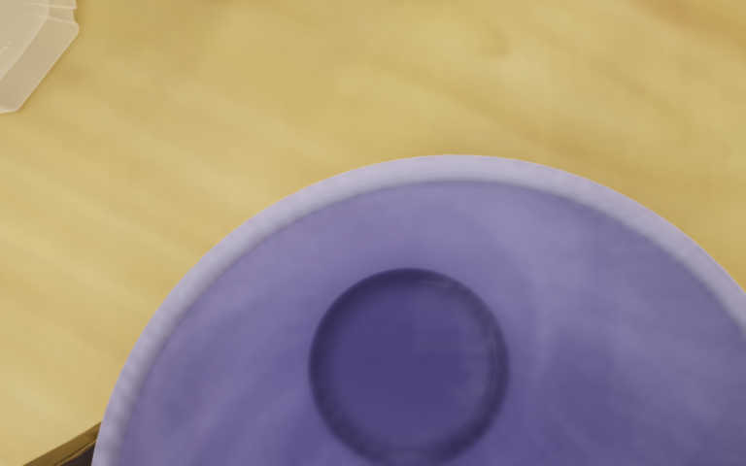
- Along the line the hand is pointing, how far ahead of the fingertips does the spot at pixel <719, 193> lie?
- 0.079 m or so.
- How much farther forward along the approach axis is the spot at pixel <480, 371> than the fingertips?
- Close to 0.046 m.
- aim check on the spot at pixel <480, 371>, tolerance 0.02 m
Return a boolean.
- False
